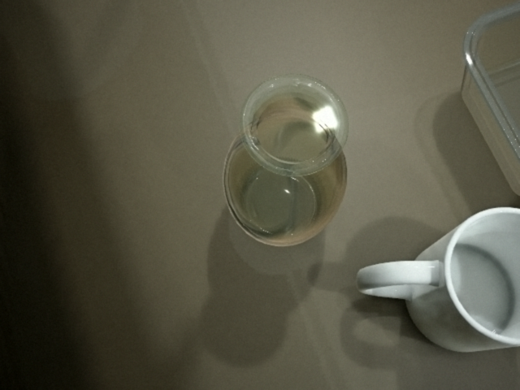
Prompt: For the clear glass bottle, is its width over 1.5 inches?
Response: yes

